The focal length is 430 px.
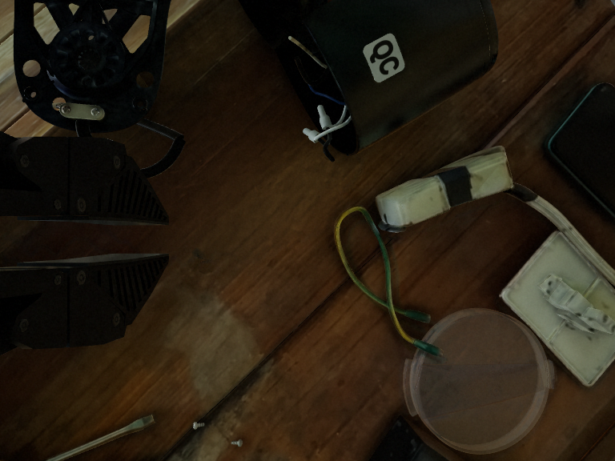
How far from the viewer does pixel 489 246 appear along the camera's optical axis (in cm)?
35.3

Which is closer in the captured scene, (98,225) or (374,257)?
(98,225)

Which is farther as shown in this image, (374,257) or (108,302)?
(374,257)

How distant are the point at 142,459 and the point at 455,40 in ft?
1.180

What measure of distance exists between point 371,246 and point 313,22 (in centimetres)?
17.1

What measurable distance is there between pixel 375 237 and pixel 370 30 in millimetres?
155

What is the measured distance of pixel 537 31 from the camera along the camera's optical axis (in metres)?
0.360

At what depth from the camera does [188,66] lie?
32.1 cm

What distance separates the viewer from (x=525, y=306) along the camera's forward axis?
1.134 ft

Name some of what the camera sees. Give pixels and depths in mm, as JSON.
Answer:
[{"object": "cream taped box", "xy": [468, 171], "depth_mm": 296}, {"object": "white extension cord", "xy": [554, 213], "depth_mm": 337}, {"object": "clear plastic lid", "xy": [484, 398], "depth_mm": 321}, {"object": "cream switch plate", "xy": [556, 304], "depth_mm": 343}]

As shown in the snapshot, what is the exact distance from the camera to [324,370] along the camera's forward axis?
0.333 meters

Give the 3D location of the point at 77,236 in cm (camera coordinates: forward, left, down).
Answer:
(30.9, 16.7, 0.4)

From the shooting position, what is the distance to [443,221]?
0.347m

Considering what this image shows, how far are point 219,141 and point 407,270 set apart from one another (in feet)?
0.588

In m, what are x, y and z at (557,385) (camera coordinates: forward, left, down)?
(0.360, -0.212, 0.131)

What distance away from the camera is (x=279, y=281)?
329 mm

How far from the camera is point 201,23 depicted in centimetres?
32.2

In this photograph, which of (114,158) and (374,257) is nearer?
(114,158)
